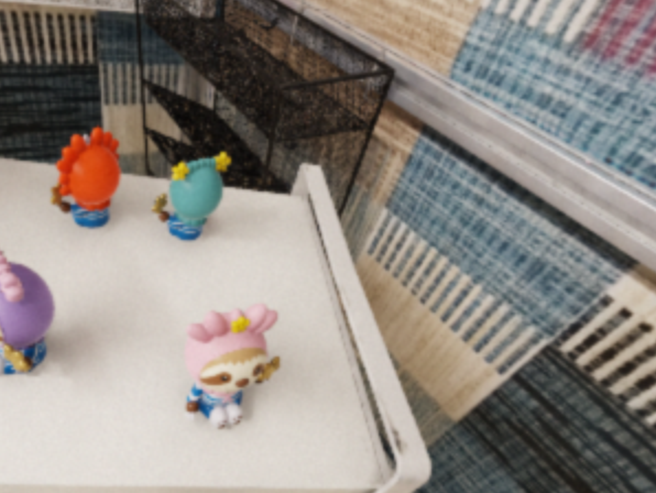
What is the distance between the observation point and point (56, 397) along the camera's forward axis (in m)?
0.127

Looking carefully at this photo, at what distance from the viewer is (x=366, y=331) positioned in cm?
17.9

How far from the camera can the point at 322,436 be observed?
0.156 m

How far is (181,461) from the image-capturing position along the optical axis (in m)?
0.127

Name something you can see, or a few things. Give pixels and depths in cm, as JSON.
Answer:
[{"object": "black mesh wire rack", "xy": [181, 115], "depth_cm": 55.3}]

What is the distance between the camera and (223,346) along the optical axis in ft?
0.411

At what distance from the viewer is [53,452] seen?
0.367ft

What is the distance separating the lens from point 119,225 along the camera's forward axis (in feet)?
0.702

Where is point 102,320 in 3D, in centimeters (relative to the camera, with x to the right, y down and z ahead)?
(-10.2, 3.3, 16.1)

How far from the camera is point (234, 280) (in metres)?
0.210
